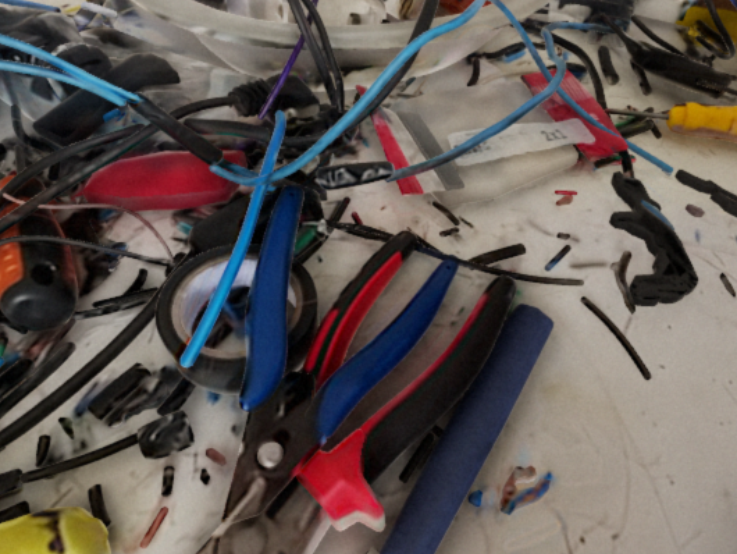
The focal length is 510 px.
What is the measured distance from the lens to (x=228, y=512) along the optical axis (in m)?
0.14

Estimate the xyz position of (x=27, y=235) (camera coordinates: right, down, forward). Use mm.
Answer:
(-127, -16, 203)

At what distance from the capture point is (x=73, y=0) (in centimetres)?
40.8

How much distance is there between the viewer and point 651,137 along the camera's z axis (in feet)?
0.89

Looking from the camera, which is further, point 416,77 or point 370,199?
point 416,77

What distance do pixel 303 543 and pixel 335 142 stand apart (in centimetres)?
19.3

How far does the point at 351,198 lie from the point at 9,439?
15.9 centimetres

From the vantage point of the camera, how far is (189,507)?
0.534 ft

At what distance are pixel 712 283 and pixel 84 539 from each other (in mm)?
238

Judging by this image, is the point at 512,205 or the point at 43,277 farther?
the point at 512,205

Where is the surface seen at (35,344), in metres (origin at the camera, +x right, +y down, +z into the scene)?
(-0.126, 0.026, 0.205)

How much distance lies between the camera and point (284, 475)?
14.4 cm

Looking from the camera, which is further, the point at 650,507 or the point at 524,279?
the point at 524,279

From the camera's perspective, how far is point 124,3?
0.40 m

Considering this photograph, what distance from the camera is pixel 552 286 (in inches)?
8.23

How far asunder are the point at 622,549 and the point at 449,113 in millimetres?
214

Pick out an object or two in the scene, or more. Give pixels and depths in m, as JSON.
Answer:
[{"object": "knife", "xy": [491, 412], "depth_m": 0.165}, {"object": "blue handled snips", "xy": [299, 425], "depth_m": 0.153}]

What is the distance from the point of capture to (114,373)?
195 millimetres
